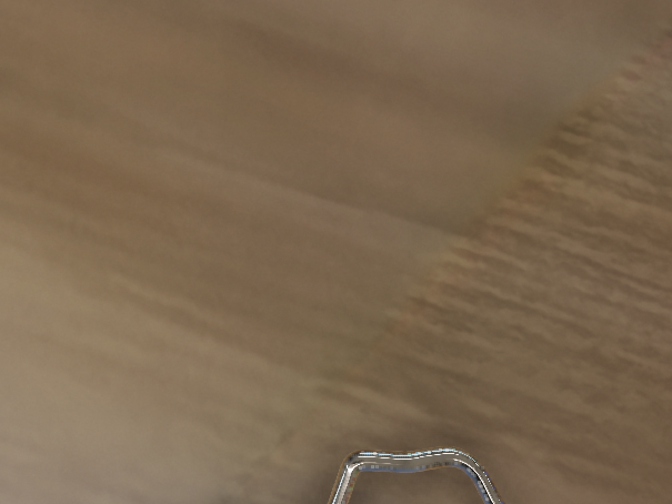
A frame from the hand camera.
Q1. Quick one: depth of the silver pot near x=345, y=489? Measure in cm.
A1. 17.1 centimetres

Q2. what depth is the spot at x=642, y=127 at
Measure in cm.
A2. 20.7 centimetres

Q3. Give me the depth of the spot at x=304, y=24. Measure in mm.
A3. 205 millimetres

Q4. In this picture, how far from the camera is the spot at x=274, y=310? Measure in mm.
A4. 199 millimetres

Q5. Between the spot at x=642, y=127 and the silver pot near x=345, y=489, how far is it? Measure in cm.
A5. 8.6 centimetres

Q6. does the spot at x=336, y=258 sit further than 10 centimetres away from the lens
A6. Yes

